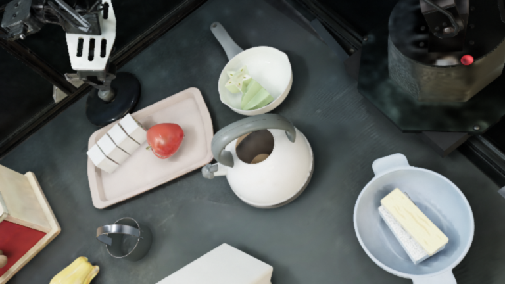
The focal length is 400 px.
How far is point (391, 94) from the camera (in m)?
0.513
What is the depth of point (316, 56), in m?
0.629
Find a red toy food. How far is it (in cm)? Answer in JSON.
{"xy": [168, 138], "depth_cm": 59.7}
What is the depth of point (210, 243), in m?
0.553
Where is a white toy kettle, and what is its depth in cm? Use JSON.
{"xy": [275, 174], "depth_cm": 50.0}
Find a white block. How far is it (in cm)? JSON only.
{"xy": [104, 163], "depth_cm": 63.8}
